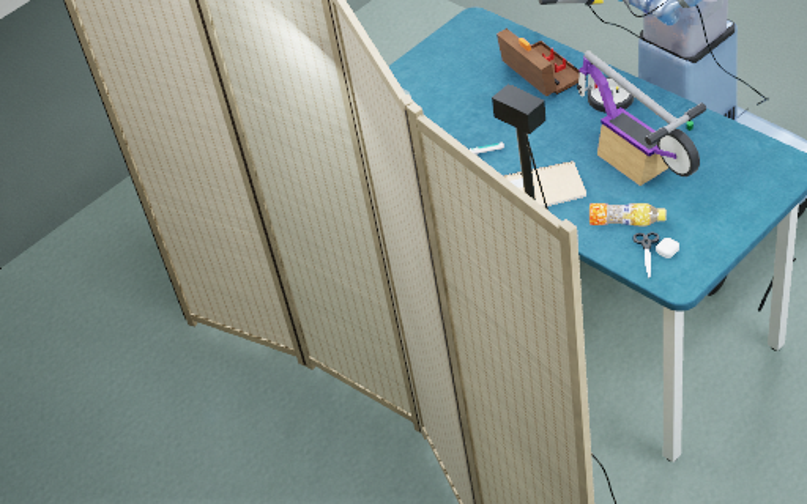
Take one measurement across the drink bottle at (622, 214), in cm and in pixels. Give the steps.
Physical size ≈ 20.3 cm
Edge pixels: (589, 214), (664, 214)
Apparent size = 664 − 589 = 75 px
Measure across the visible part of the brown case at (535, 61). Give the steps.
Physical size ≈ 27.5 cm
Edge pixels: (499, 33), (568, 87)
Apparent size = √((568 − 499)² + (87 − 33)²) = 88 px
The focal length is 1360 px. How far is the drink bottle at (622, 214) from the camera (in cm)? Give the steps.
Depth = focal length × physical size / apparent size = 1360 × 20.3 / 75 = 368.1 cm
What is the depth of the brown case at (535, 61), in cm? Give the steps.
Depth = focal length × physical size / apparent size = 1360 × 27.5 / 88 = 425.0 cm
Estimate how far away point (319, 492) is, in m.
4.240
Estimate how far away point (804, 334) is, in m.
4.409
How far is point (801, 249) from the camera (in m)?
4.666
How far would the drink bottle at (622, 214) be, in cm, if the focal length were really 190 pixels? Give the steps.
Depth = focal length × physical size / apparent size = 190 × 20.3 / 75 = 51.4 cm
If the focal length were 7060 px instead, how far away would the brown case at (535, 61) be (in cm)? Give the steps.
Depth = focal length × physical size / apparent size = 7060 × 27.5 / 88 = 2206.2 cm
